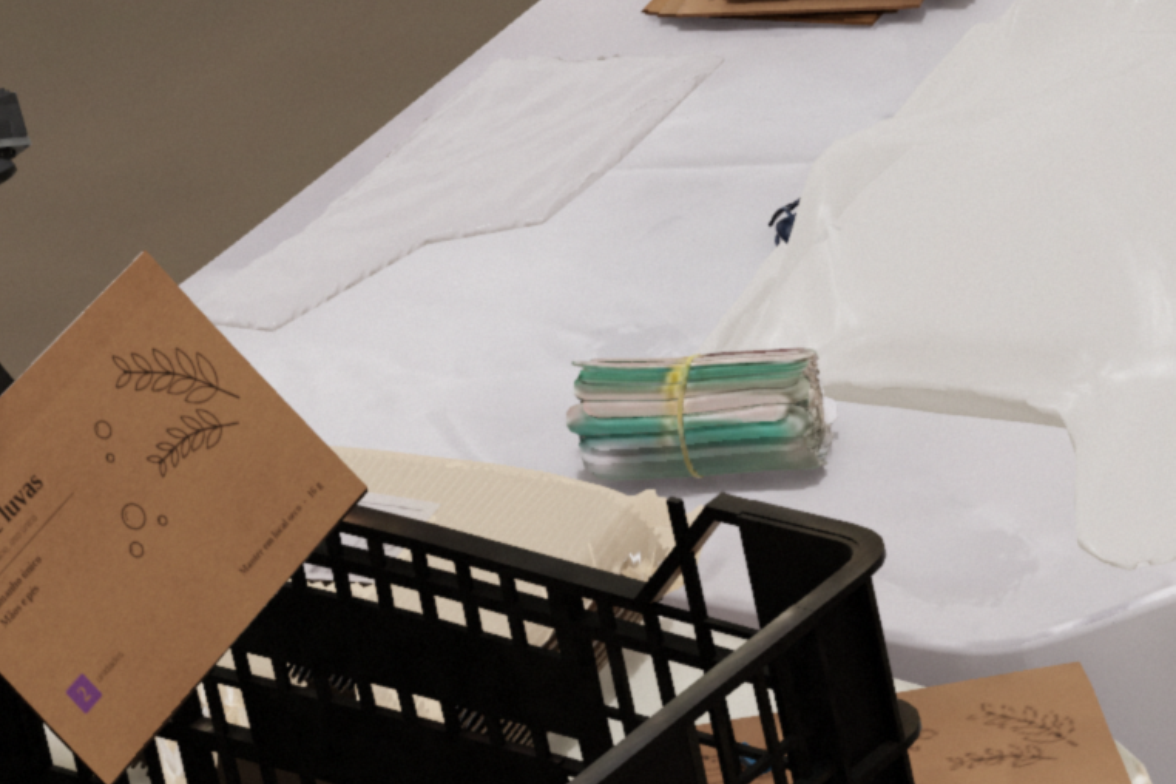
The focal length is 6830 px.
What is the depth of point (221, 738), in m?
2.776
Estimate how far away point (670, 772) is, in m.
2.373
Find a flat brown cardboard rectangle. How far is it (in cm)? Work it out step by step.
Position in the image: (178, 534)
Edge pixels: (0, 395), (242, 633)
Span in the image = √((242 - 0)² + (633 - 395)²) = 339 px
Actual span ≈ 12.7 cm
Depth = focal length · actual span / span in the image = 6830 · 12.7 / 339 = 255.9 cm
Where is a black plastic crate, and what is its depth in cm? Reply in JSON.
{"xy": [812, 582], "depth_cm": 247.8}
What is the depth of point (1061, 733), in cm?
271.2
